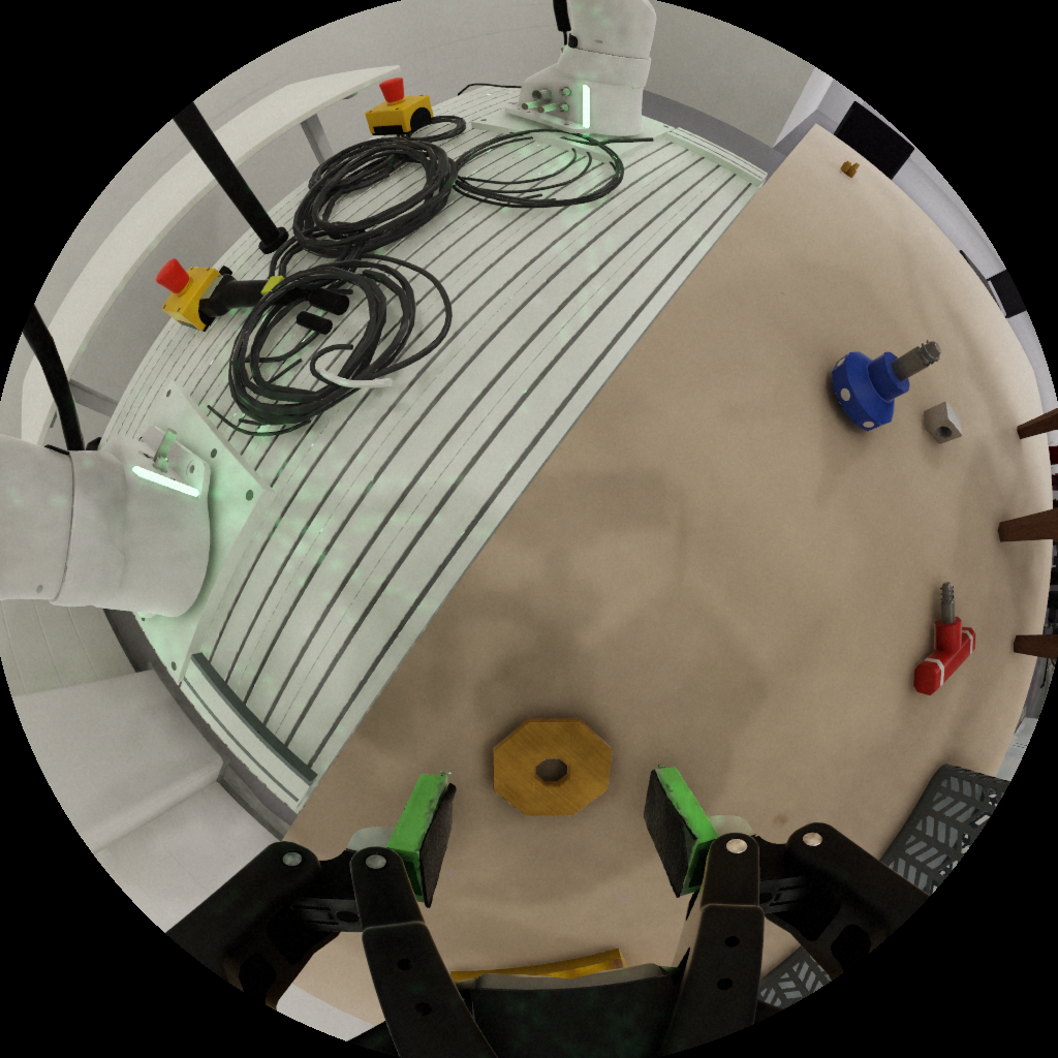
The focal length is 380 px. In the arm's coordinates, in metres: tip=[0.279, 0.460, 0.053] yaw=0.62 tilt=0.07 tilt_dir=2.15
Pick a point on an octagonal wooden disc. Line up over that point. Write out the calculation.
Octagonal wooden disc: pixel (510, 753)
Going straight down, the gripper lands at: (549, 767)
Error right in the picture ≈ -0.014 m
Error up in the picture ≈ 0.009 m
Picture right, in the arm's axes = (cos(yaw), sin(yaw)) = (cos(0.62), sin(0.62)) = (0.814, 0.581)
Picture up, in the arm's axes = (-sin(yaw), cos(yaw)) = (-0.581, 0.814)
Move = error right × picture right + error up × picture up = -0.014 × (0.814, 0.581) + 0.009 × (-0.581, 0.814) = (-0.017, -0.001) m
New position = tip + move = (0.279, 0.460) + (-0.017, -0.001) = (0.262, 0.459) m
Distance to move = √((-0.017)² + (-0.001)²) = 0.017 m
Lined up already (within 0.02 m)? 0.017 < 0.02, so yes
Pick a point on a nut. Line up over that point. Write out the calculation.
Nut: pixel (939, 424)
Going straight down, the gripper lands at: (549, 767)
Error right in the picture ≈ 0.239 m
Error up in the picture ≈ 0.150 m
Picture right, in the arm's axes = (cos(yaw), sin(yaw)) = (cos(0.62), sin(0.62)) = (0.814, 0.581)
Picture up, in the arm's axes = (-sin(yaw), cos(yaw)) = (-0.581, 0.814)
Move = error right × picture right + error up × picture up = 0.239 × (0.814, 0.581) + 0.150 × (-0.581, 0.814) = (0.107, 0.261) m
New position = tip + move = (0.279, 0.460) + (0.107, 0.261) = (0.386, 0.721) m
Distance to move = √(0.107² + 0.261²) = 0.282 m
Lined up already (within 0.02 m)? 0.282 ≥ 0.02, so no
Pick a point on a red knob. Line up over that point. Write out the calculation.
Red knob: pixel (927, 677)
Going straight down, the gripper lands at: (549, 767)
Error right in the picture ≈ 0.206 m
Error up in the picture ≈ 0.006 m
Picture right, in the arm's axes = (cos(yaw), sin(yaw)) = (cos(0.62), sin(0.62)) = (0.814, 0.581)
Picture up, in the arm's axes = (-sin(yaw), cos(yaw)) = (-0.581, 0.814)
Move = error right × picture right + error up × picture up = 0.206 × (0.814, 0.581) + 0.006 × (-0.581, 0.814) = (0.164, 0.125) m
New position = tip + move = (0.279, 0.460) + (0.164, 0.125) = (0.443, 0.585) m
Distance to move = √(0.164² + 0.125²) = 0.206 m
Lined up already (within 0.02 m)? 0.206 ≥ 0.02, so no
